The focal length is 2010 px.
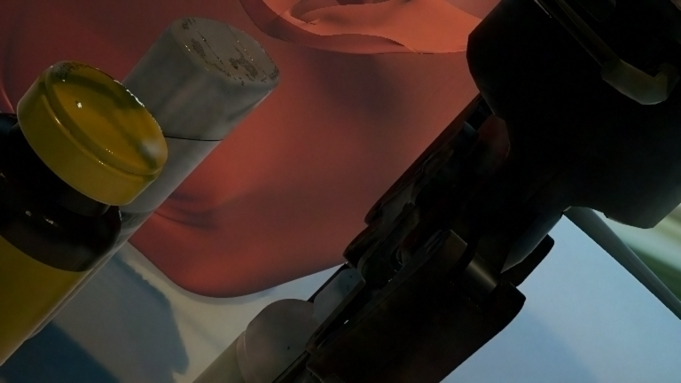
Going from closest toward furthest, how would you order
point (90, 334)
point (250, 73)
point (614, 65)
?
point (614, 65)
point (250, 73)
point (90, 334)

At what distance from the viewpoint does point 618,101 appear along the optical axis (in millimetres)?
518

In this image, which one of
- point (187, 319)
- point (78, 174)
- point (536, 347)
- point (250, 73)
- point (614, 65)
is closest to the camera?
point (614, 65)

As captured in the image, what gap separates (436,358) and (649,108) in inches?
3.33

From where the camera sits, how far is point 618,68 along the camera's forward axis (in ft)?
1.572

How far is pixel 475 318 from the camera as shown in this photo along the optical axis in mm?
511

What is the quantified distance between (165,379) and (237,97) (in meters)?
0.136

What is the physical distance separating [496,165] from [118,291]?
0.659 feet

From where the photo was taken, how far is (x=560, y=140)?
524mm

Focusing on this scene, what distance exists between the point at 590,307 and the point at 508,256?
0.501 meters

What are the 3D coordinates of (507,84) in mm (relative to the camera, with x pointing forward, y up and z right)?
(530, 28, 44)

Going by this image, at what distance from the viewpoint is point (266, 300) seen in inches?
30.37

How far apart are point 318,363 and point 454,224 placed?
0.052m

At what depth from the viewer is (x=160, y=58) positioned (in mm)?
570

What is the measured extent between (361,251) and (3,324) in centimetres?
12.5

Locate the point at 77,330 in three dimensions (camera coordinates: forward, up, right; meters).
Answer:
(0.658, -0.045, -0.086)

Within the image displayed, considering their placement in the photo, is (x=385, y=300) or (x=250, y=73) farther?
(x=250, y=73)

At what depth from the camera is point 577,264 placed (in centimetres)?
105.9

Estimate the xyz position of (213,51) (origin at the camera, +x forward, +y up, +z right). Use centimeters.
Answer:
(57.7, 4.0, -3.7)

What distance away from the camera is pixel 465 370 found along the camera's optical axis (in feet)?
2.816

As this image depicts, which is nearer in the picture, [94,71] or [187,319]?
[94,71]

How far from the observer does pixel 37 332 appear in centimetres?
63.1

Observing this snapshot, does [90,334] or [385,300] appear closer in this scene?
[385,300]
